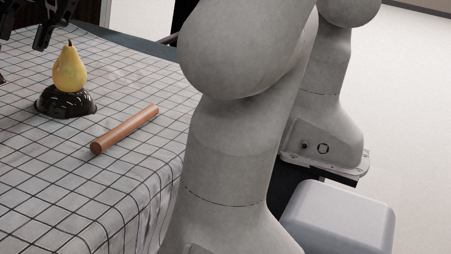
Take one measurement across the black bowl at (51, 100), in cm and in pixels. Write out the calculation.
Real size ≈ 12.8 cm
Edge pixels: (36, 99), (97, 106)
Size in the image = sqrt((97 - 36)^2 + (106 - 99)^2) = 61 px
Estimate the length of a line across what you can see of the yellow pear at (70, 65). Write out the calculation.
Real size ≈ 6.6 cm
Edge pixels: (52, 74), (81, 60)
Size in the image = sqrt((81 - 52)^2 + (74 - 60)^2) = 32 px
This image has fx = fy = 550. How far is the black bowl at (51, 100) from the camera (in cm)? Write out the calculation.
Distance from the camera = focal length * real size / size in the image = 550 * 12.8 / 61 = 115.4 cm
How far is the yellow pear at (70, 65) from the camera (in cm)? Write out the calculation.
Distance from the camera = focal length * real size / size in the image = 550 * 6.6 / 32 = 113.4 cm
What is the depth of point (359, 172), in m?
1.094
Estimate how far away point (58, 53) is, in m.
1.490
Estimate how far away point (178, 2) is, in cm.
257.0
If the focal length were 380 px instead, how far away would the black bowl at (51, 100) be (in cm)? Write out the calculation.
Distance from the camera = focal length * real size / size in the image = 380 * 12.8 / 61 = 79.7 cm
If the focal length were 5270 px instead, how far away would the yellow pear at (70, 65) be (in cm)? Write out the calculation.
Distance from the camera = focal length * real size / size in the image = 5270 * 6.6 / 32 = 1086.9 cm
